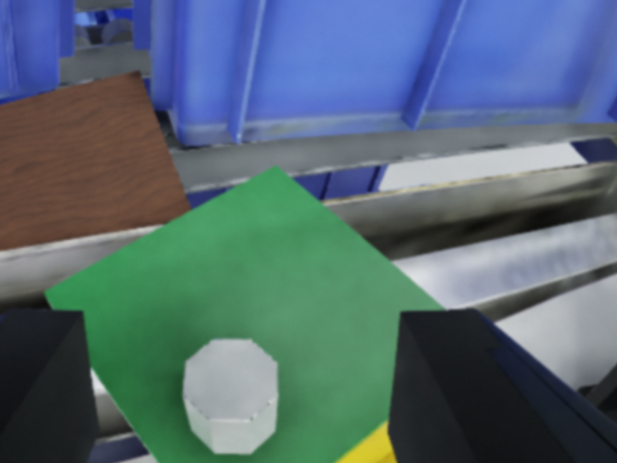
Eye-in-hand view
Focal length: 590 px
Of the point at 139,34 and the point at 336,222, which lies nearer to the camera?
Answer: the point at 336,222
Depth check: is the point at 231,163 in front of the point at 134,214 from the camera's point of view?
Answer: no
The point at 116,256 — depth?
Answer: 15.5 cm
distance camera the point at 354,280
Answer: 15.5 cm
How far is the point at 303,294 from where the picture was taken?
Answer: 15.1 cm
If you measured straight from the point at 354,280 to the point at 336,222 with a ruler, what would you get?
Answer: 2.1 cm
